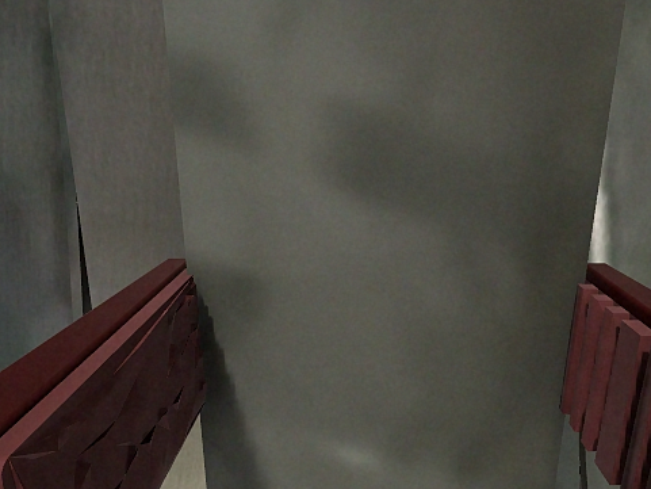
- Need the closer of the spot at pixel 485,137 and the spot at pixel 14,432 to the camera. Reply in plain English.
- The spot at pixel 485,137 and the spot at pixel 14,432 differ in depth, and the closer of them is the spot at pixel 14,432.
- Find the depth of the spot at pixel 58,151. Round it. Reply in plain English.
- The camera depth at the spot at pixel 58,151 is 14cm.
- For this image, determine the depth of the spot at pixel 209,233. Round it. Reply in plain English.
- The distance between the camera and the spot at pixel 209,233 comes out to 7cm.
- Next, the distance between the spot at pixel 590,397 and the spot at pixel 14,432. Round it. Reply in plain English.
- The direct distance between the spot at pixel 590,397 and the spot at pixel 14,432 works out to 6cm.
- Is the spot at pixel 417,191 less than 11cm from the camera? (yes/no)
- yes
- distance camera the spot at pixel 628,402
Round it. Reply in plain English.
- The estimated depth of the spot at pixel 628,402 from the camera is 5cm.
- What's the camera's distance to the spot at pixel 590,397? Round it. Reply in plain English.
- From the lens, the spot at pixel 590,397 is about 6cm away.
